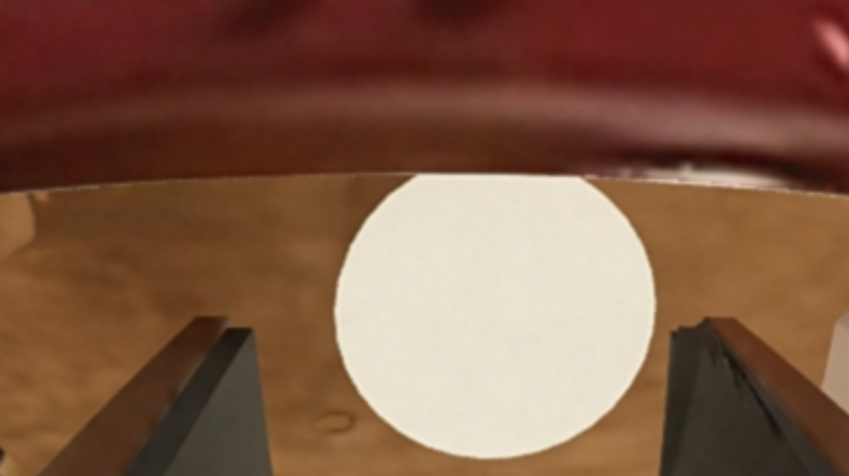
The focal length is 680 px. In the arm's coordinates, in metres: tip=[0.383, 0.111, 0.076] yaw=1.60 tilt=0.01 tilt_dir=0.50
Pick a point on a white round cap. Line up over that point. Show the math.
White round cap: pixel (502, 313)
Where the gripper would land: (463, 379)
Gap right in the picture ≈ 0.004 m
Gap up in the picture ≈ 0.009 m
Picture right, in the arm's axes = (cos(yaw), sin(yaw)) = (cos(1.60), sin(1.60)) = (-0.029, 1.000)
Picture up, in the arm's axes = (-sin(yaw), cos(yaw)) = (-1.000, -0.029)
Move = gap right * picture right + gap up * picture up = 0.004 * (-0.029, 1.000) + 0.009 * (-1.000, -0.029) = (-0.009, 0.004) m
New position = tip + move = (0.383, 0.111) + (-0.009, 0.004) = (0.374, 0.115) m
Length of the move = sqrt((-0.009)^2 + 0.004^2) = 0.010 m
Lined up before moving (within 0.02 m)? 0.010 < 0.02, so yes
